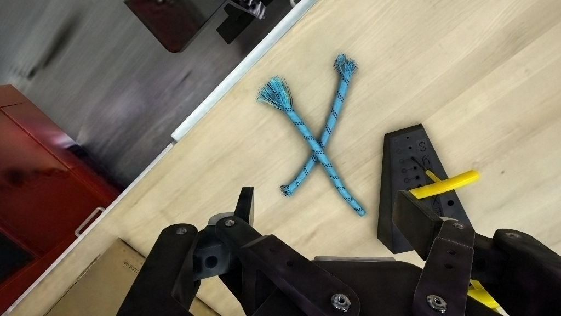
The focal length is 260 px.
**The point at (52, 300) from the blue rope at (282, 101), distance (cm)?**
71.3 cm

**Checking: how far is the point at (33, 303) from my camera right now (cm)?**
60.9 cm

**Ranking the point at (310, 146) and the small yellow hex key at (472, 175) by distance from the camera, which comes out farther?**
the point at (310, 146)

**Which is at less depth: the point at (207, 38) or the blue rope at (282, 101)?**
the blue rope at (282, 101)

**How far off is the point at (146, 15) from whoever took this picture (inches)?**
19.4 in

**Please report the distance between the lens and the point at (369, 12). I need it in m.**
0.350 m

